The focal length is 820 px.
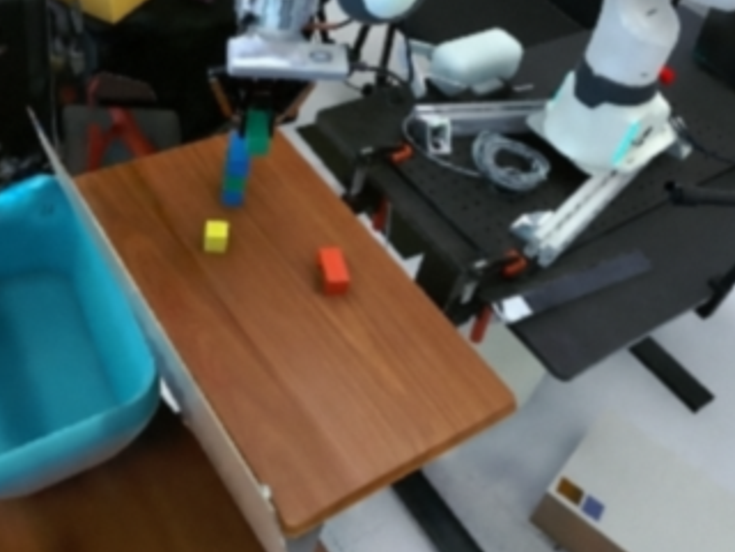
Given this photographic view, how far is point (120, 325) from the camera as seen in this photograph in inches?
39.16

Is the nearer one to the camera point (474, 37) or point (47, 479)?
point (47, 479)

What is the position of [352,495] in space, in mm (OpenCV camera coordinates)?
(-17, 239, 903)

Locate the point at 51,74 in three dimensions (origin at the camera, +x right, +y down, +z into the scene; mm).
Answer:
(-819, -521, 2048)

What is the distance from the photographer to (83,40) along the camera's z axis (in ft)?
6.502

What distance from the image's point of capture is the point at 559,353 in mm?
1108

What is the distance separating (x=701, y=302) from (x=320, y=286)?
1.864 feet

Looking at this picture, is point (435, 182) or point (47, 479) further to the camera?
point (435, 182)

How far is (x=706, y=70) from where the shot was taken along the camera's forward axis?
5.505 ft

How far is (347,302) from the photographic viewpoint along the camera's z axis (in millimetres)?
1079

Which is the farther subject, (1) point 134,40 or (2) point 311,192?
(1) point 134,40

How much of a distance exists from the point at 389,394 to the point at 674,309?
0.470 metres

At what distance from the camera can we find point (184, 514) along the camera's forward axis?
99.0cm

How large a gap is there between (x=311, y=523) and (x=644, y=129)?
814 millimetres

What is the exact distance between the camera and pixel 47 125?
82.51 inches

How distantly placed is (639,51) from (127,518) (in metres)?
0.924

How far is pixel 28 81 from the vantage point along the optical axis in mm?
1958
